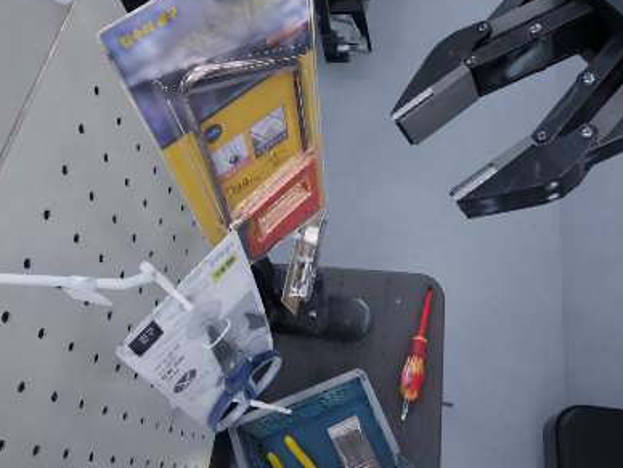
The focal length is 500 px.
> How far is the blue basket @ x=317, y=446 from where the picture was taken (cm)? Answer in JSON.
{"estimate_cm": 77.3}
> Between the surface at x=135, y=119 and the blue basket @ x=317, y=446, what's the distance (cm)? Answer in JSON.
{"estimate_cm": 60.5}
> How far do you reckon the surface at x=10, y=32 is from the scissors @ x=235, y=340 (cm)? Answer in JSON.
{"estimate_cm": 19.7}
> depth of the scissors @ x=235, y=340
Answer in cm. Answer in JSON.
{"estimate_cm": 29.2}
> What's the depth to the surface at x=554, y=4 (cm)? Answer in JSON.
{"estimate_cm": 22.0}
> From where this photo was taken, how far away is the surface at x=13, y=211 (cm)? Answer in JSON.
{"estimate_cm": 24.0}
